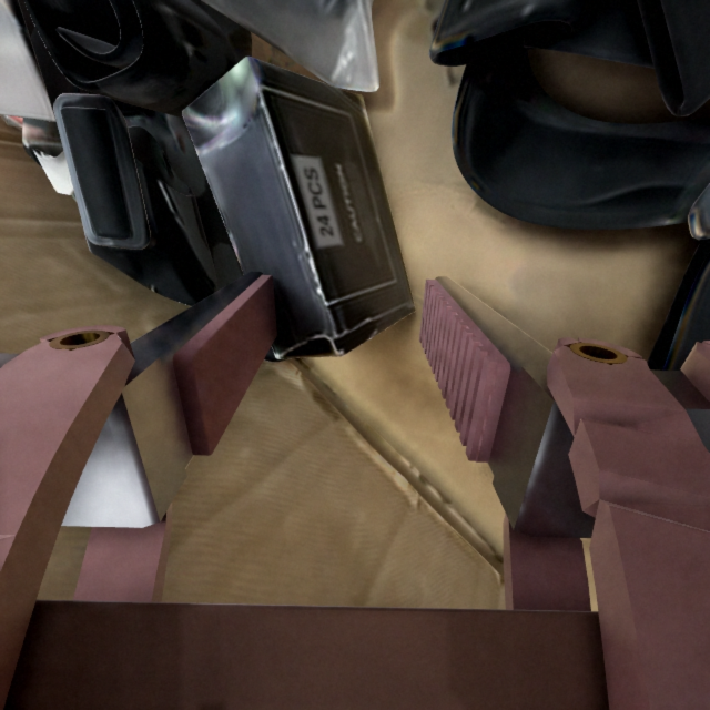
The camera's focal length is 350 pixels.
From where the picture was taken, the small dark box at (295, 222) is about 0.092 meters away.
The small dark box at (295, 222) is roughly 0.055 meters across.
